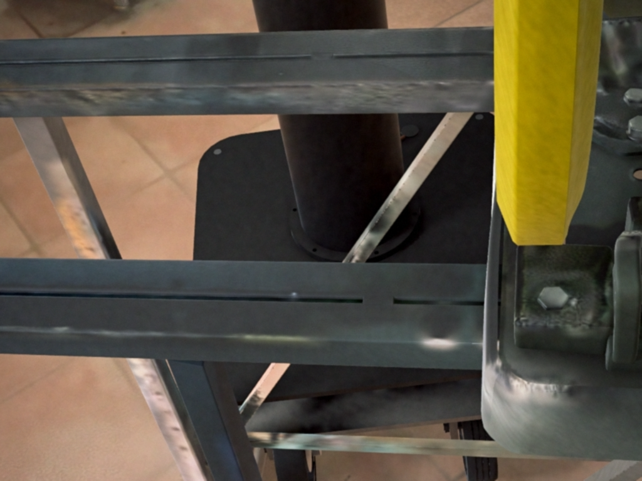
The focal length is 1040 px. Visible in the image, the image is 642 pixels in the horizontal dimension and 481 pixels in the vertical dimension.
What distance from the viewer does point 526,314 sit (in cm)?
54.0

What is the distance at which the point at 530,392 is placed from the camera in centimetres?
53.8

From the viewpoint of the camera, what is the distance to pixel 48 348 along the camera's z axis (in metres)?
0.705

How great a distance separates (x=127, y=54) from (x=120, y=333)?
0.302 meters

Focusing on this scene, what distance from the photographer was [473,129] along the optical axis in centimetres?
163.2

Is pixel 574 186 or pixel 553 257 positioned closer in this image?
pixel 574 186

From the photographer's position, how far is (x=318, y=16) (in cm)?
118.2

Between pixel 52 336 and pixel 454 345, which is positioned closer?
pixel 454 345

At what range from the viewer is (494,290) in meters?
0.584

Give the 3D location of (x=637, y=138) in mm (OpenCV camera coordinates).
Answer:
(195, -63, 641)

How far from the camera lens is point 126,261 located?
0.716 metres

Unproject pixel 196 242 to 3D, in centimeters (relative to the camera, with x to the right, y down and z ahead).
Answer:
(-18.5, 0.3, 154.8)

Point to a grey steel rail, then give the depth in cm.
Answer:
[154, 292], 69.5 cm

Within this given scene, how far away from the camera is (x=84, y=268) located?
717 mm

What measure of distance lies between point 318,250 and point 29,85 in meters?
0.673

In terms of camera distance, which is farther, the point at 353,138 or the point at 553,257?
the point at 353,138

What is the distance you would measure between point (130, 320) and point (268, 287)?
0.093m

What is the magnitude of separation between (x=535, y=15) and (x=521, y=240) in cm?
10.8
